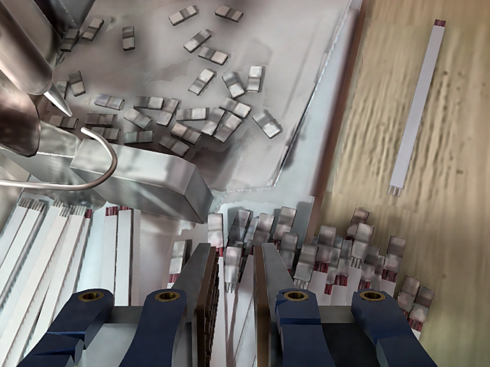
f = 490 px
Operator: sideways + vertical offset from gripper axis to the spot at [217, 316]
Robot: Left by 8 millimeters, down by 23 millimeters.
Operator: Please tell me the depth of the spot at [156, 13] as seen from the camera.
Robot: 281 millimeters.
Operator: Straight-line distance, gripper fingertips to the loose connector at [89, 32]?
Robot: 178 millimeters.
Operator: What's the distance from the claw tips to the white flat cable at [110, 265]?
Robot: 75 millimeters.
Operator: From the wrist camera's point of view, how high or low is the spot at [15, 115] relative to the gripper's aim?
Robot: Up by 57 millimeters.
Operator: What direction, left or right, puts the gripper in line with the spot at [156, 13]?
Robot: Left.
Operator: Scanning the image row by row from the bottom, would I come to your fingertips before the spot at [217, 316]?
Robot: No.
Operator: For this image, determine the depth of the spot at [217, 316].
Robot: 195 millimeters.
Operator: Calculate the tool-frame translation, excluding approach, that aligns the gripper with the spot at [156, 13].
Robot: Left by 48 millimeters, up by 113 millimeters.
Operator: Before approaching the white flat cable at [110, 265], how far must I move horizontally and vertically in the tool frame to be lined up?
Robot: Left by 59 millimeters, down by 12 millimeters.
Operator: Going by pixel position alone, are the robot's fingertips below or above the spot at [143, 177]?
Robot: Below.
